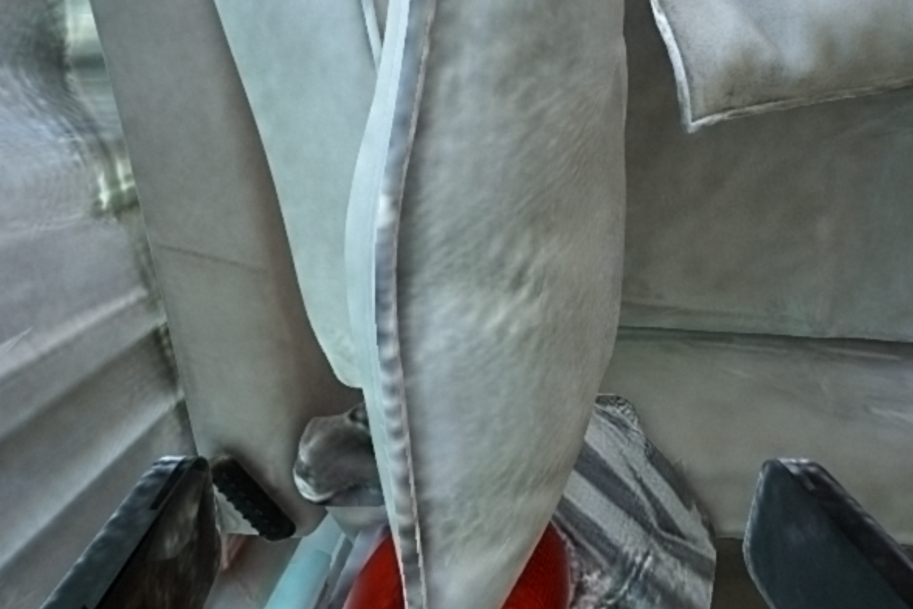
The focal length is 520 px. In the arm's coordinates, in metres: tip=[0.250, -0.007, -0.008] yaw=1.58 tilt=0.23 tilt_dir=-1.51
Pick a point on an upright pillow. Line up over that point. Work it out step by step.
Upright pillow: at (520, 236)
Going straight down, the gripper lands at: (514, 287)
Error right in the image ~ 0.000 m
Error up in the image ~ 0.017 m
Image right, in the arm's axes = (cos(yaw), sin(yaw)) = (cos(1.58), sin(1.58)) = (-0.009, 1.000)
Image up, in the arm's axes = (-sin(yaw), cos(yaw)) = (-1.000, -0.009)
Move = error right * image right + error up * image up = 0.000 * (-0.009, 1.000) + 0.017 * (-1.000, -0.009) = (-0.017, 0.000) m
Goal = tip + move = (0.250, -0.007) + (-0.017, 0.000) = (0.233, -0.007) m
Length of the move = sqrt((-0.017)**2 + 0.000**2) = 0.017 m
Lined up before moving (within 0.02 m)? 0.017 < 0.02, so yes
